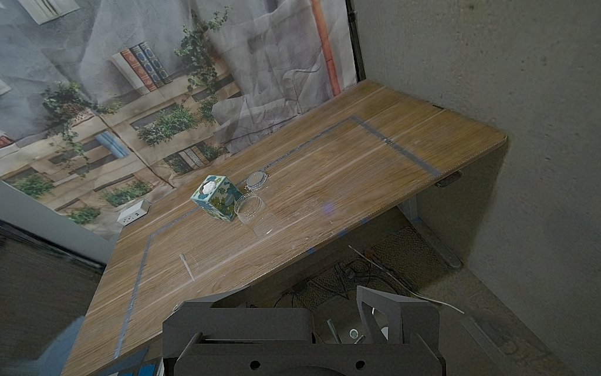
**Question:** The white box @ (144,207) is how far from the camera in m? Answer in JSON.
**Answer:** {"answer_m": 1.126}

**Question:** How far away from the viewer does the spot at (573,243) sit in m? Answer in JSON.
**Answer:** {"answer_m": 0.587}

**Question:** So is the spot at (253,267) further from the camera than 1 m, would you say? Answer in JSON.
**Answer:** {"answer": false}

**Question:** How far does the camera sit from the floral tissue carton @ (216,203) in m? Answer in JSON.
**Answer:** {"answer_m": 0.764}

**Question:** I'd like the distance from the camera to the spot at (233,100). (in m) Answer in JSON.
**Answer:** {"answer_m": 1.031}

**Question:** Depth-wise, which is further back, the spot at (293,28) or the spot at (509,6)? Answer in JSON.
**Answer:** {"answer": "spot at (293,28)"}

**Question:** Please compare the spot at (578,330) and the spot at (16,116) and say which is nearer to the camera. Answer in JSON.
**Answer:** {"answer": "spot at (578,330)"}

